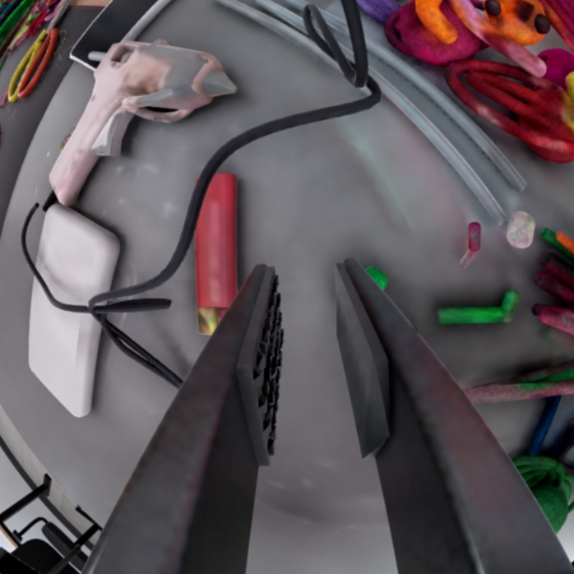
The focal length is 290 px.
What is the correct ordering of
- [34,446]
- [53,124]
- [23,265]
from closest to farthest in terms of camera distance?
[53,124] < [23,265] < [34,446]

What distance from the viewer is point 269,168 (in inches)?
5.42

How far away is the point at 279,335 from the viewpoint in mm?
76

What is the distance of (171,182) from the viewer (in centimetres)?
15.0

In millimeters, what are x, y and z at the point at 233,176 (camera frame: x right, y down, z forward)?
(-26, -53, 133)

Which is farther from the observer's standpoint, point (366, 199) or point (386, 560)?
point (386, 560)

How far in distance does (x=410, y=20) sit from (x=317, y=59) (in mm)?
56

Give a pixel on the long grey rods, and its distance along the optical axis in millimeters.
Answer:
(396, 95), 113 millimeters

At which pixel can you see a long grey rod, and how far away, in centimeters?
(443, 99), 10.8 centimeters

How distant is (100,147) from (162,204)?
57 mm

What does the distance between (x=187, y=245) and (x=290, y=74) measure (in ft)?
0.376

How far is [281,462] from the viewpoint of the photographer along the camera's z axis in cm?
15.5

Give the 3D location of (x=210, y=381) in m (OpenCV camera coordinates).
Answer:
(-0.010, 0.012, 0.036)

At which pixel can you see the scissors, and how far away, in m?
(21, 92), 0.189 m

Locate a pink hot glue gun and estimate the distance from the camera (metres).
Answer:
(186, 88), 0.113 metres

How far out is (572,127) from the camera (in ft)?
0.229

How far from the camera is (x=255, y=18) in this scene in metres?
0.123

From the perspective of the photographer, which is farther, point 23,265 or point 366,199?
point 23,265

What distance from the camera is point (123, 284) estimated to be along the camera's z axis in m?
0.165

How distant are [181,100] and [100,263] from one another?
0.101 metres

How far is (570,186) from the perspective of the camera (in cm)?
10.2

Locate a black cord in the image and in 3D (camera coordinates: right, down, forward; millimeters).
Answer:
[350, 71], at (21, -71, 77)
